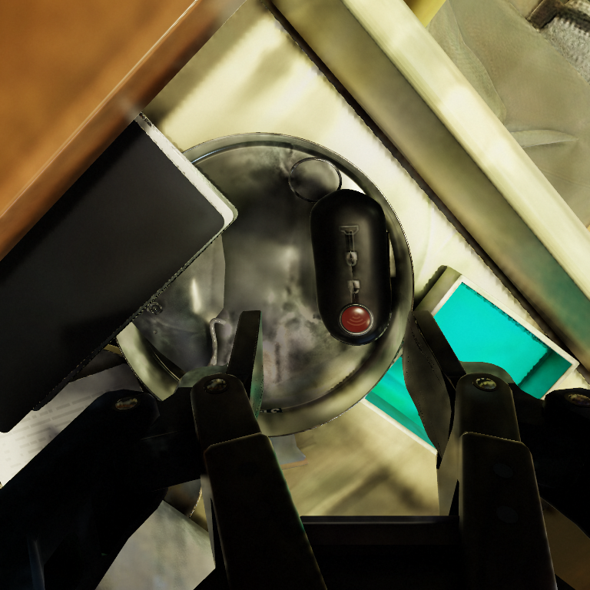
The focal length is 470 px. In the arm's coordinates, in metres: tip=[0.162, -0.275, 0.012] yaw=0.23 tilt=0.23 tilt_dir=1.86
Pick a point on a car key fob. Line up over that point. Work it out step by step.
Car key fob: at (346, 285)
Where the gripper would land: (325, 302)
Offset right in the image ≈ 0.009 m
Offset up in the image ≈ 0.008 m
Image right, in the arm's axes = (cos(yaw), sin(yaw)) = (cos(0.23), sin(0.23)) = (0.974, 0.228)
Image up, in the arm's axes = (-sin(yaw), cos(yaw)) = (-0.228, 0.974)
Move = offset right * image right + offset up * image up = 0.009 * (0.974, 0.228) + 0.008 * (-0.228, 0.974) = (0.007, 0.010) m
Target = tip + move = (0.162, -0.275) + (0.007, 0.010) = (0.169, -0.265) m
Distance to move = sqrt(0.007^2 + 0.010^2) = 0.012 m
Lined up already (within 0.02 m)? 0.012 < 0.02, so yes
